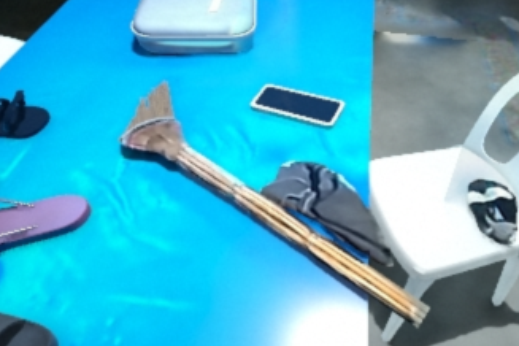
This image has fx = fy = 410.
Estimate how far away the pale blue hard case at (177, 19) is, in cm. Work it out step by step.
Actual size ≈ 26.5 cm
Endpoints: (133, 19), (255, 19)
Apparent size = 255 − 133 = 122 px
Depth = focal length × actual size / apparent size = 410 × 26.5 / 122 = 89.1 cm
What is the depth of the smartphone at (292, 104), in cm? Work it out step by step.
Actual size ≈ 17.5 cm
Endpoints: (257, 96), (339, 116)
Apparent size = √((339 − 257)² + (116 − 96)²) = 84 px
Depth = focal length × actual size / apparent size = 410 × 17.5 / 84 = 85.4 cm
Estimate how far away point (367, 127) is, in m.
0.796
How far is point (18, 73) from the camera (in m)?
0.876
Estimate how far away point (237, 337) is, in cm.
52.9
